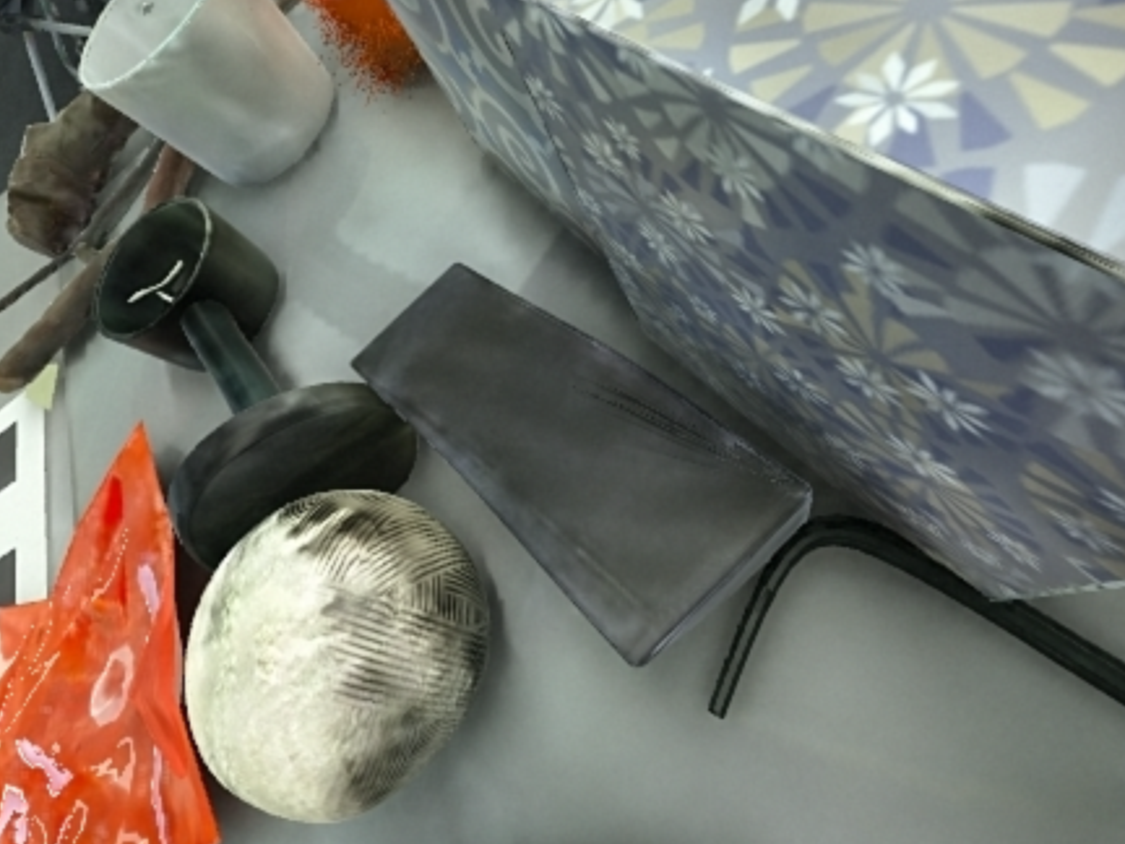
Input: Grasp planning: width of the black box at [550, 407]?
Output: 5.2 cm.
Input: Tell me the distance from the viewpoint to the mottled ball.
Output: 13.2 cm.
